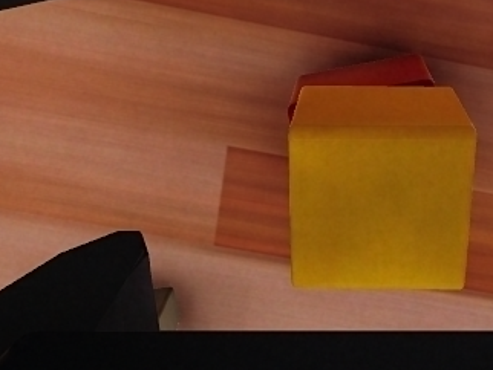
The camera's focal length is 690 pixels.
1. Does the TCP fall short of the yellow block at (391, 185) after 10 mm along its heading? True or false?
True.
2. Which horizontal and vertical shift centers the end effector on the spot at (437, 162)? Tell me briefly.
13 mm right and 14 mm up to line up with the spot at (437, 162).
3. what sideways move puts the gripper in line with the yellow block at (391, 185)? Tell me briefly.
It's 6 mm right.
